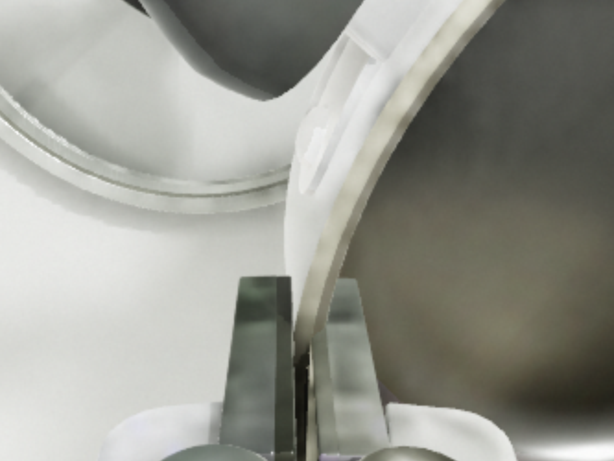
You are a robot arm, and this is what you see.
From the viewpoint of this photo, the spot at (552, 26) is 140mm away.
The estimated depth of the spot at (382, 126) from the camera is 72mm.
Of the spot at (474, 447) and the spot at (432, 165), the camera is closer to the spot at (474, 447).
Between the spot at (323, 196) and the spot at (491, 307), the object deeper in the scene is the spot at (491, 307).
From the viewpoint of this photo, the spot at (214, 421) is 70mm away.
